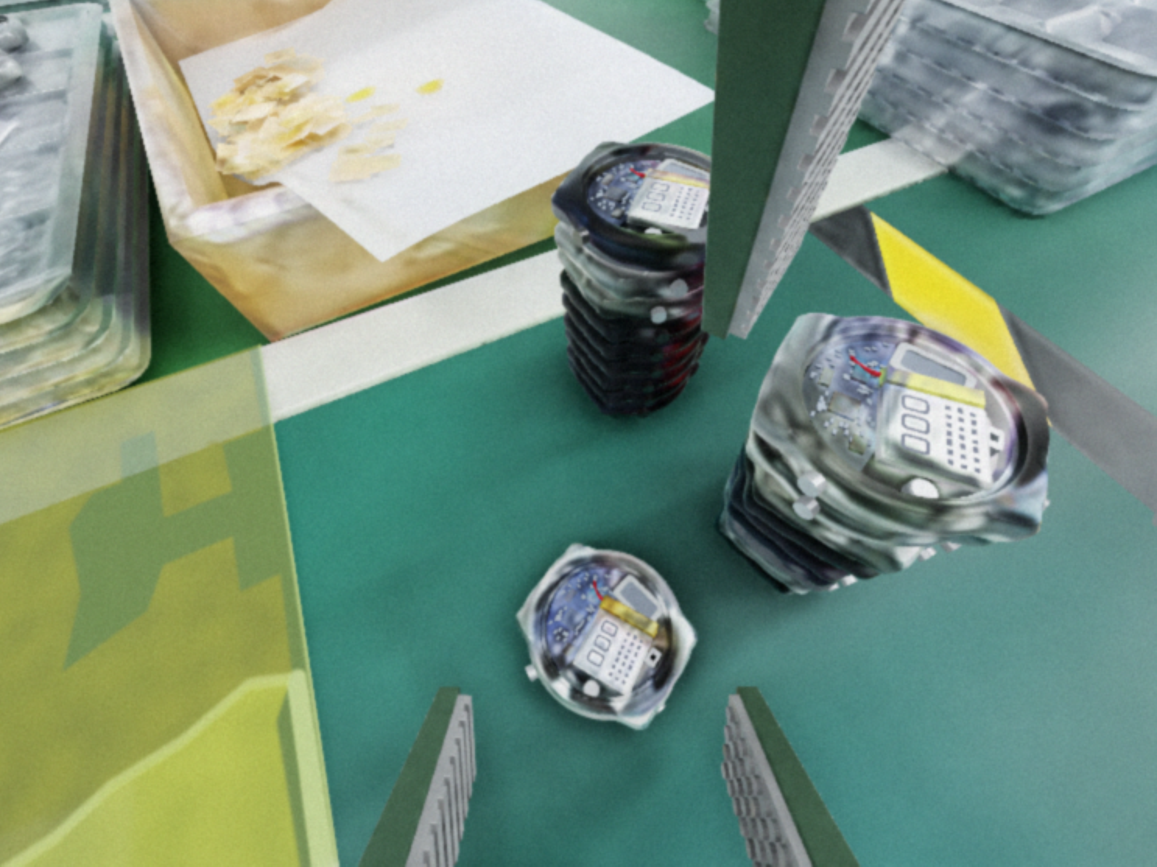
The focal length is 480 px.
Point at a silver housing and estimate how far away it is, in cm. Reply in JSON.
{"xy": [626, 673], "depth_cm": 12.9}
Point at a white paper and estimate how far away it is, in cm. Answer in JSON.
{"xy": [494, 41], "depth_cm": 24.6}
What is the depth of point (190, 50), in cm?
30.5
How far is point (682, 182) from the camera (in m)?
0.12
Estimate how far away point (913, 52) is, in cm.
26.9
